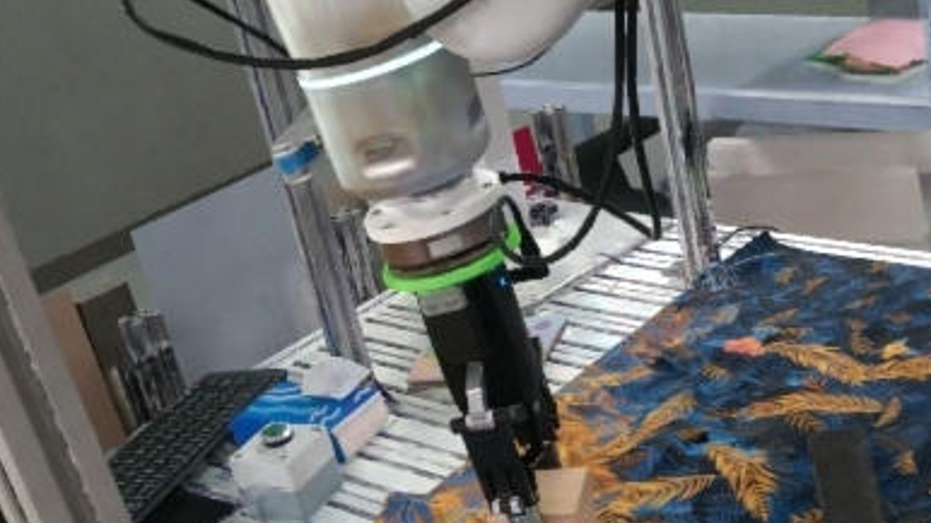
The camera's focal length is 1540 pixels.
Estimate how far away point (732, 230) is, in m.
1.955
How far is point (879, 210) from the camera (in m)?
2.156
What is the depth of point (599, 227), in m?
2.008
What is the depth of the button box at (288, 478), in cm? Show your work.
Actual size ≈ 10.0 cm
Endpoints: (271, 424), (303, 522)
Size in the image = √((303 - 271)² + (522 - 424)²) = 103 px
Distance = focal length · actual size / size in the image = 1540 · 10.0 / 103 = 149.5 cm
